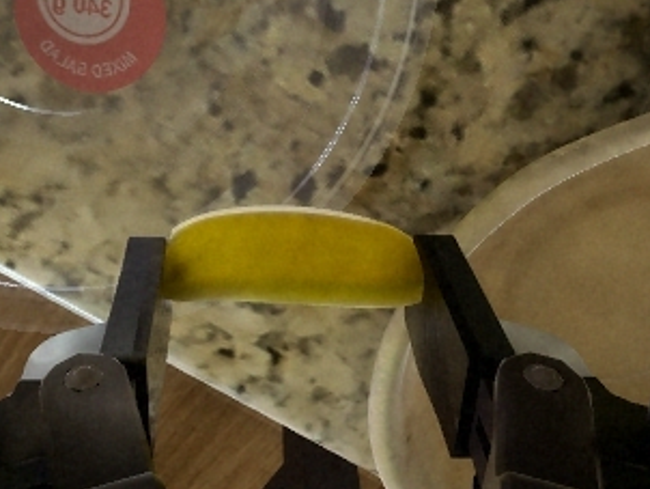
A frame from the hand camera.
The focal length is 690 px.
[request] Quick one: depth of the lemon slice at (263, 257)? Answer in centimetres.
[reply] The lemon slice at (263, 257) lies at roughly 12.2 centimetres from the camera.
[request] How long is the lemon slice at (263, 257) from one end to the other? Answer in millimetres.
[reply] The estimated length of the lemon slice at (263, 257) is 48 millimetres.
